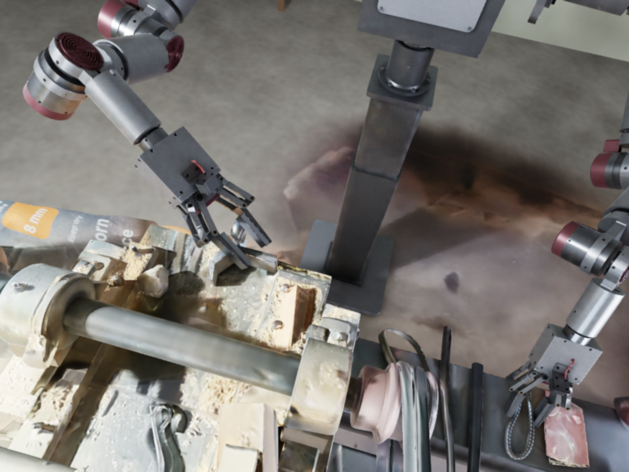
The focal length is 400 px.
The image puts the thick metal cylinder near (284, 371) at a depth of 0.472 m.
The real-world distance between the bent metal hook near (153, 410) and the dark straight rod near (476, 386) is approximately 0.622 m.
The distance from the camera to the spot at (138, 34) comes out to 0.671 m.
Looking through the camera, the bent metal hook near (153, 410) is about 0.511 m away.
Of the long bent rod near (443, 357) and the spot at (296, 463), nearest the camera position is the spot at (296, 463).
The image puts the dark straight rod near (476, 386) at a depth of 0.821 m.
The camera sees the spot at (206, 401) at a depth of 0.537 m.
